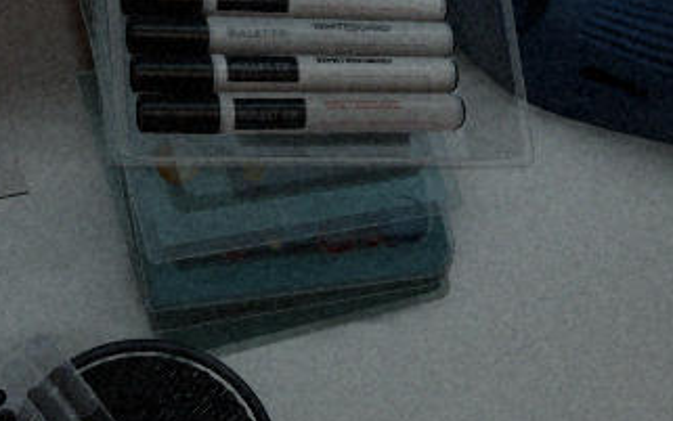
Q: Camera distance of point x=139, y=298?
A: about 580 mm
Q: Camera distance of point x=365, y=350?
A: about 602 mm
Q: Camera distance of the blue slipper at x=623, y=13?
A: about 637 mm
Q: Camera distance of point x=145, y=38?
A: about 541 mm
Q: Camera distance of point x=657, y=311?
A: about 653 mm
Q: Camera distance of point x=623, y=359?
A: about 638 mm
